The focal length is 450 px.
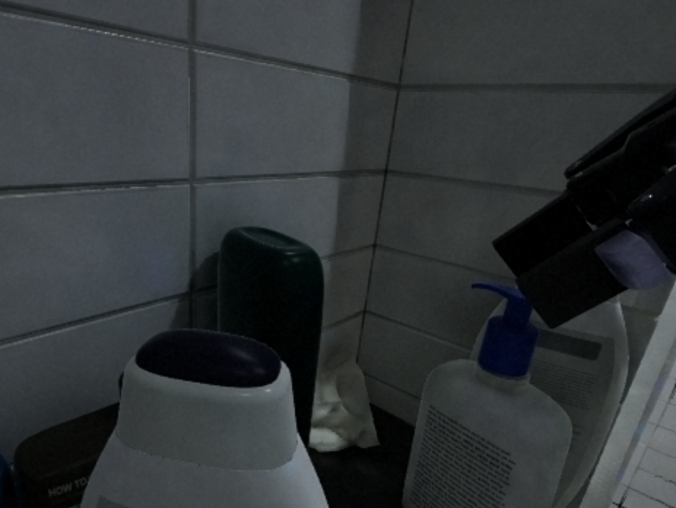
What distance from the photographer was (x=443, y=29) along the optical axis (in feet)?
1.337

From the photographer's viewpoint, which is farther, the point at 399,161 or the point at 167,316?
the point at 399,161

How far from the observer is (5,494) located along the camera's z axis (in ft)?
0.601

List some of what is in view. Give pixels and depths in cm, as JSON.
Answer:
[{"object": "white lotion bottle", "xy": [513, 464], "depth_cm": 27.9}]

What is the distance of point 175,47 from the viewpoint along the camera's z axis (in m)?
0.247

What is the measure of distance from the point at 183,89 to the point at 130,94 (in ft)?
0.108

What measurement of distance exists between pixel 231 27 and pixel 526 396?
288 mm

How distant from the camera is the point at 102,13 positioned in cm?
21.2

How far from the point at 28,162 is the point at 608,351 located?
0.370 m

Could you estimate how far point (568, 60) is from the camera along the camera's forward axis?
36.0cm

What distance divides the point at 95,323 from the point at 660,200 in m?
0.257

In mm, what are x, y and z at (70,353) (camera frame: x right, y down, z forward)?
(-151, 57, 230)

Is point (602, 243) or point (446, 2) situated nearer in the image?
point (602, 243)

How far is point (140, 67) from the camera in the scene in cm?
23.3

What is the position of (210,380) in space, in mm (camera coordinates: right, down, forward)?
(-37, 36, 120)

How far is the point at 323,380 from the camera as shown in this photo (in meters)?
0.444

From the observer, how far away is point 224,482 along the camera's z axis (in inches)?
4.88
